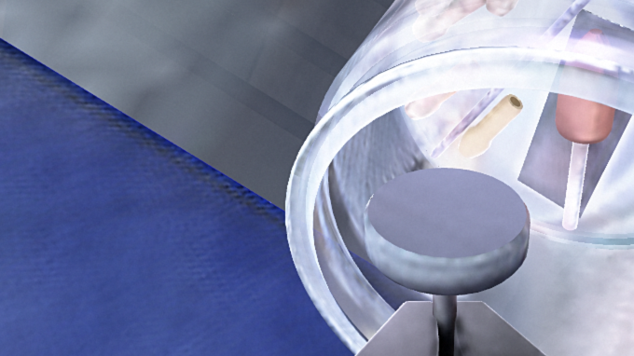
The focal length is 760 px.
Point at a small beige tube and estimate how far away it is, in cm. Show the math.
Pixel: (504, 113)
Edges: (461, 154), (518, 97)
Size in pixels = sqrt((518 - 461)^2 + (154 - 97)^2) = 81 px
Physical size ≈ 1.6 cm
Depth = focal length * physical size / size in pixels = 760 * 1.6 / 81 = 15.0 cm
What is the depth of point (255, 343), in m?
0.157
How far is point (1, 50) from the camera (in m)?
0.180
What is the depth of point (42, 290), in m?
0.146
